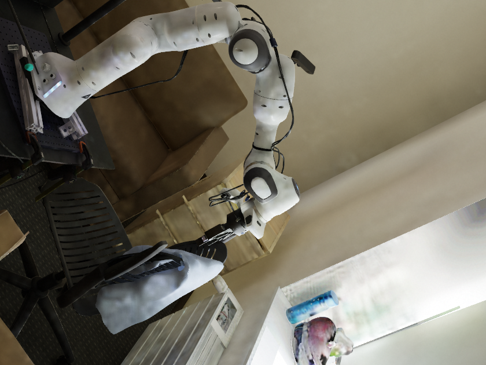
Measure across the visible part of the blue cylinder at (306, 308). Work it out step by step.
True size ≈ 23.1 cm
Endpoints: (287, 317), (336, 296)
Size in the image = √((336 - 287)² + (317 - 296)²) = 53 px
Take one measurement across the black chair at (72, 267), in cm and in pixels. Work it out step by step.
True size ≈ 56.9 cm
Endpoints: (10, 326), (120, 223)
Size in the image = √((120 - 10)² + (326 - 223)²) = 151 px
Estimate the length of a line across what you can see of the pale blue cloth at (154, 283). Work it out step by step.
True size ≈ 40.8 cm
Endpoints: (101, 317), (200, 256)
Size in the image = √((200 - 101)² + (317 - 256)²) = 116 px
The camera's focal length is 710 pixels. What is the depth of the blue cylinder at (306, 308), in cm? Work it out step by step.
Distance = focal length · true size / size in the image = 710 · 23.1 / 53 = 309.5 cm
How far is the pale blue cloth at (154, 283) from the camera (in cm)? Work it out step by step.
Distance = focal length · true size / size in the image = 710 · 40.8 / 116 = 249.7 cm
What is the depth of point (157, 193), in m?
3.207
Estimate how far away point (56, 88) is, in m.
2.094
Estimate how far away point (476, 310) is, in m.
2.797
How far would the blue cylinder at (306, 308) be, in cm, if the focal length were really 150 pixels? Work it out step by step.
Distance = focal length · true size / size in the image = 150 · 23.1 / 53 = 65.4 cm
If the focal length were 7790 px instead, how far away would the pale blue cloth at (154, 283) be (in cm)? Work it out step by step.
Distance = focal length · true size / size in the image = 7790 · 40.8 / 116 = 2739.9 cm
